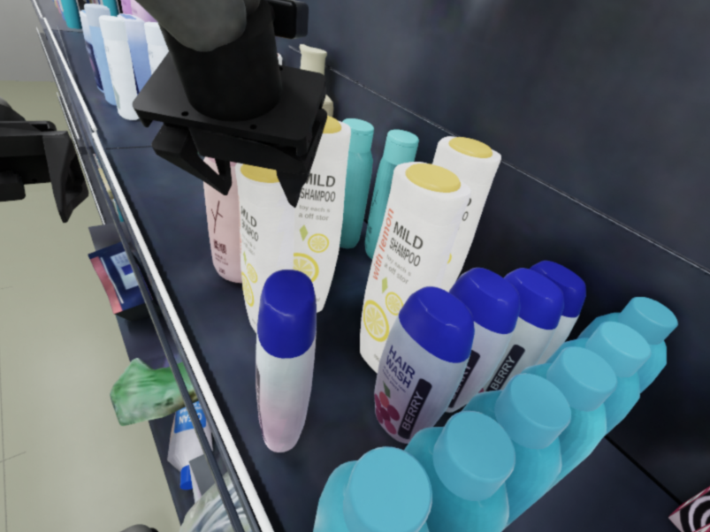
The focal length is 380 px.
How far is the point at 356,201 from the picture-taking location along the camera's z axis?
0.51 meters

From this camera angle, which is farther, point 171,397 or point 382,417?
point 171,397

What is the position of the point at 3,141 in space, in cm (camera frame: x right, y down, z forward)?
(-30.4, -10.8, 35.8)

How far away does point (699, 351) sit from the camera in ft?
0.93

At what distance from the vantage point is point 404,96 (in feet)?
1.62

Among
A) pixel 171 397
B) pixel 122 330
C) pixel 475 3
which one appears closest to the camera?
pixel 475 3

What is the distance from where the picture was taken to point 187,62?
0.666 feet

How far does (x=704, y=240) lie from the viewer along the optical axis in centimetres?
26.7

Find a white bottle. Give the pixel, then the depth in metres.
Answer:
(420,377), 0.274 metres

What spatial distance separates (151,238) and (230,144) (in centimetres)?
34.0

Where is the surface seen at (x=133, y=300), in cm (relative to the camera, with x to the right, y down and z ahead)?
(-65.6, 10.3, 118.4)

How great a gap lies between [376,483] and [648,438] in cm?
33.3

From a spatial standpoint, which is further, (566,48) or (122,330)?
(122,330)

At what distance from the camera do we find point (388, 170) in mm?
465

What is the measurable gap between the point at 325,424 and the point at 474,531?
0.630ft

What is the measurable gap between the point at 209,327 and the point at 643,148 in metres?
0.44

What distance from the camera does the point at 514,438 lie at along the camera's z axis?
0.636ft

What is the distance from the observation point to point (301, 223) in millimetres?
369
